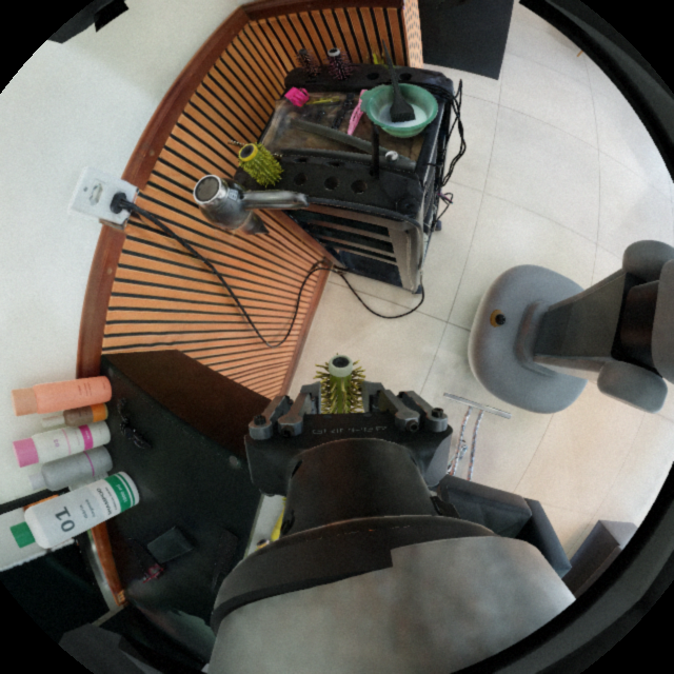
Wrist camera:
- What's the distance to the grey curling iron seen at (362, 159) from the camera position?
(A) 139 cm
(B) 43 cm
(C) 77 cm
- (B) 43 cm
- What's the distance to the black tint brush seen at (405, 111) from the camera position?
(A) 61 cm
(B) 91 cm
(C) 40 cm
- (C) 40 cm
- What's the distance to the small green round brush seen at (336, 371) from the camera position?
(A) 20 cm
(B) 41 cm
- (A) 20 cm
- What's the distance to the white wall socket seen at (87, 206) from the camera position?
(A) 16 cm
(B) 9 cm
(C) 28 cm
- (C) 28 cm
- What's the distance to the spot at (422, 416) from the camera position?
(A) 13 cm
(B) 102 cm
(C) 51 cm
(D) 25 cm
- (A) 13 cm
